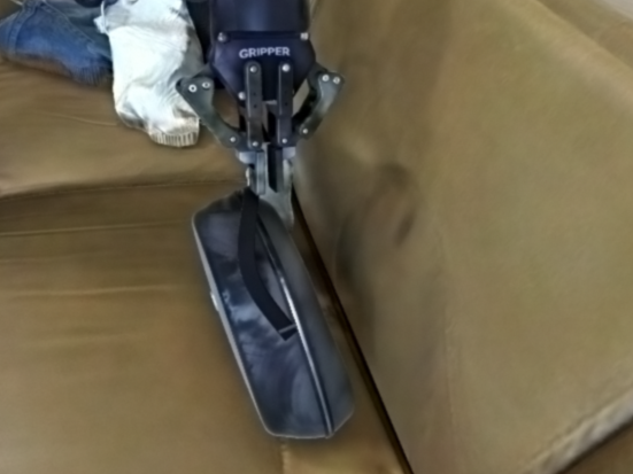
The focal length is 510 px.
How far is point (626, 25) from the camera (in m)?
0.348
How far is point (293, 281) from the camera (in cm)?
43.4
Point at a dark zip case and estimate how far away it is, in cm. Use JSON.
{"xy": [248, 237], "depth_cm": 41.2}
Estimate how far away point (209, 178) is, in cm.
84.5
